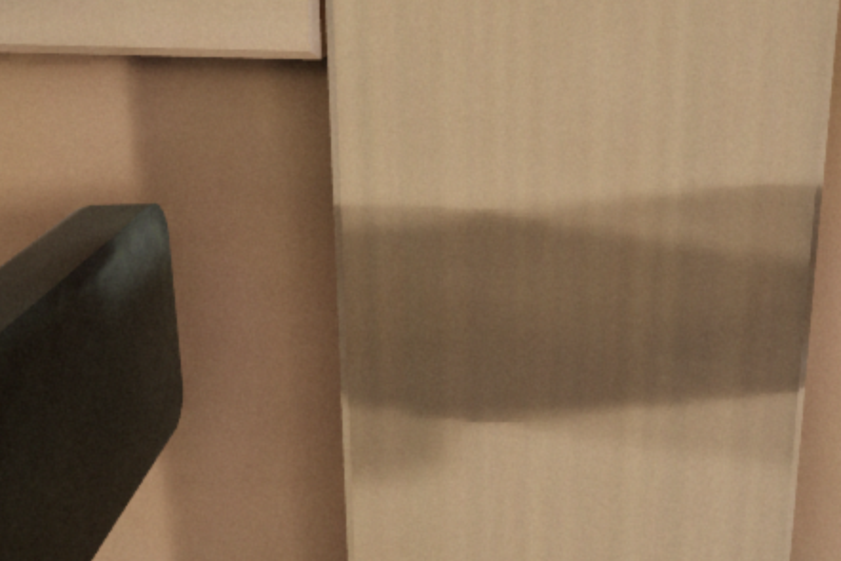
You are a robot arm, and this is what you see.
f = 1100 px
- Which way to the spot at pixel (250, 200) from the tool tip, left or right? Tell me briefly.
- Left, no doubt.
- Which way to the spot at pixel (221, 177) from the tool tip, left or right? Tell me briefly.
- Left, no doubt.
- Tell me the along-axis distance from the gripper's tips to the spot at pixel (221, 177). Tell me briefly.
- 0.02 m more.
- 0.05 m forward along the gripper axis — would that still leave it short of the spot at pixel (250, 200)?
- No.
